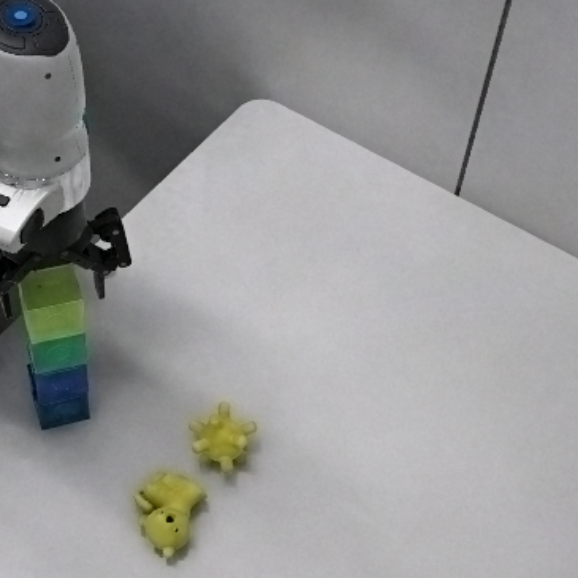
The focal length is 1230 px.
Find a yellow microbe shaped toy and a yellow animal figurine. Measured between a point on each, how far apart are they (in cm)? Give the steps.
Yellow microbe shaped toy: at (214, 444), depth ≈ 129.3 cm
Yellow animal figurine: at (174, 499), depth ≈ 127.0 cm
Difference in the image plane ≈ 6.8 cm
Depth difference = 129.3 - 127.0 = 2.3 cm
Straight-line distance = √(difference in the image plane² + depth difference²) = √(6.8² + 2.3²) = 7.2 cm
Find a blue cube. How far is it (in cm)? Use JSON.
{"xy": [59, 384], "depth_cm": 128.4}
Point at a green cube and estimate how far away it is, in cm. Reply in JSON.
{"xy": [49, 361], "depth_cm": 124.7}
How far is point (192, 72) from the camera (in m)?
1.734
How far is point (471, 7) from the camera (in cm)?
138.2
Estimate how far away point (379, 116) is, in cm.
158.0
